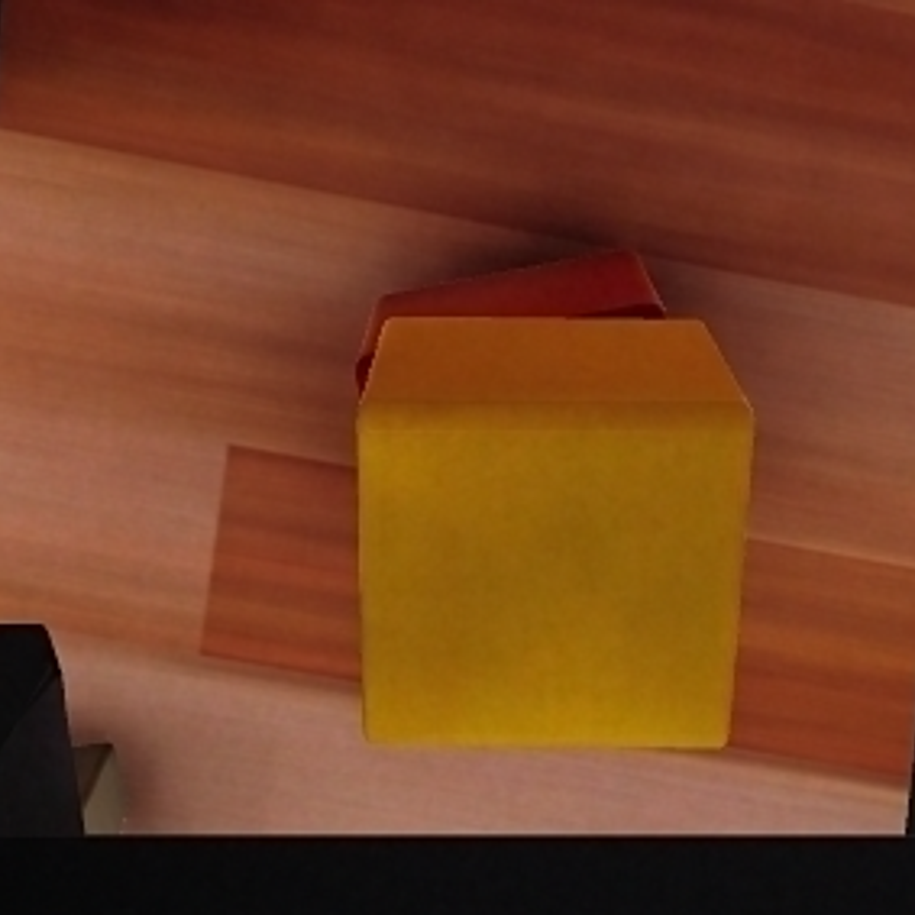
**I'd like to know the width of the yellow block located at [573, 528].**
29 mm

**For this image, determine the depth of the yellow block located at [573, 528].**
110 mm

